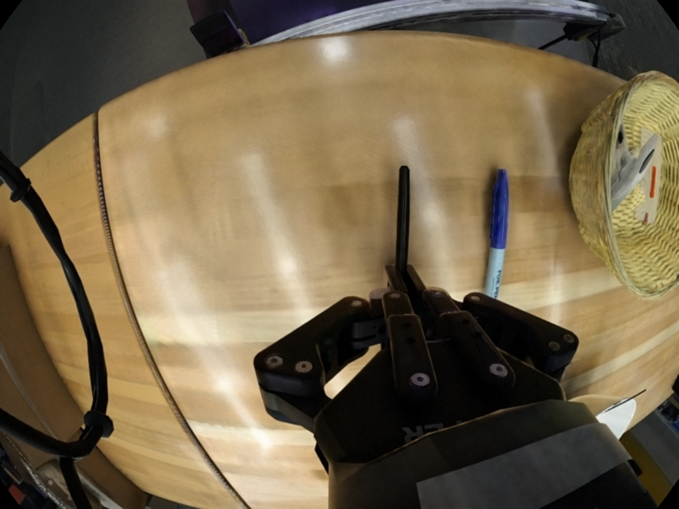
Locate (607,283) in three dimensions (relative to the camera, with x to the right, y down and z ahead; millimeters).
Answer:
(258, 28, 181)

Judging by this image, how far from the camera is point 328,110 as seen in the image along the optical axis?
0.496 feet

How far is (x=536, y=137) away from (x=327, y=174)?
0.149 metres

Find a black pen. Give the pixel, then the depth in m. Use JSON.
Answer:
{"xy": [404, 236], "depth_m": 0.150}

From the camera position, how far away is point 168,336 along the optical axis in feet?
0.648

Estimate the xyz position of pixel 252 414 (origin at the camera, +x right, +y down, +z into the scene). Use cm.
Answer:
(-8.0, 14.6, 21.9)

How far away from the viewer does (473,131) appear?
0.499 feet

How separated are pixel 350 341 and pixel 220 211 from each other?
116 millimetres

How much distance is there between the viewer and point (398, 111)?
0.150m

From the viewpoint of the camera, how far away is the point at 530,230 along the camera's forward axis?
0.169m

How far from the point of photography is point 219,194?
16.6 centimetres

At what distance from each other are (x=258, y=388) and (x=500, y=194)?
0.759ft

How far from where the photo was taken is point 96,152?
15.5 centimetres

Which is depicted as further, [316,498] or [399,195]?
[316,498]

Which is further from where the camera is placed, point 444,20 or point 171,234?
point 444,20

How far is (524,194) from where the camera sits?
6.38 inches

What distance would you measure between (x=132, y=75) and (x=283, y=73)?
1457 mm

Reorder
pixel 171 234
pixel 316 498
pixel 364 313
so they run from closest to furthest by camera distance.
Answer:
1. pixel 364 313
2. pixel 171 234
3. pixel 316 498
